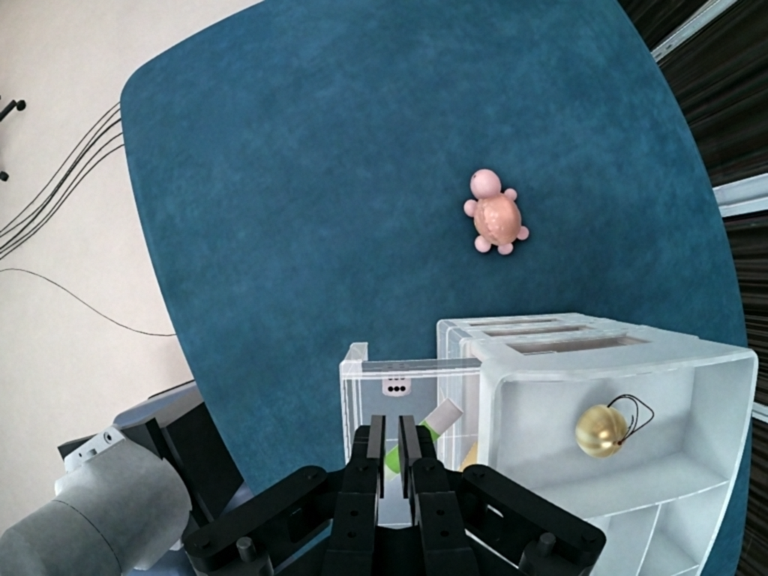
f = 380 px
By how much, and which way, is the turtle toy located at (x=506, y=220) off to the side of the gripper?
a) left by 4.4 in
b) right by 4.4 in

b

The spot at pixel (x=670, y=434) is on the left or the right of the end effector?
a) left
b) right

b

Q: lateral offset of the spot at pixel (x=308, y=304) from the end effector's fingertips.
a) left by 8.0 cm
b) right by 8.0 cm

a

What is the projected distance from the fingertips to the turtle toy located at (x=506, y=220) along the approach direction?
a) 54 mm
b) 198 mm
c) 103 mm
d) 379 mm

b

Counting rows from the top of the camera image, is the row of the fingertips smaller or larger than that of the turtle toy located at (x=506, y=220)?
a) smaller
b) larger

b

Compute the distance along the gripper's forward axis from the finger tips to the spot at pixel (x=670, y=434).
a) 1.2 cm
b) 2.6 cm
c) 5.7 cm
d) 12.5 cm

a

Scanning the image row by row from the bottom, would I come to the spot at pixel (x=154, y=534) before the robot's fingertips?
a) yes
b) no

a

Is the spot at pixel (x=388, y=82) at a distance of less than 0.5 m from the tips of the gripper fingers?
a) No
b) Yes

b

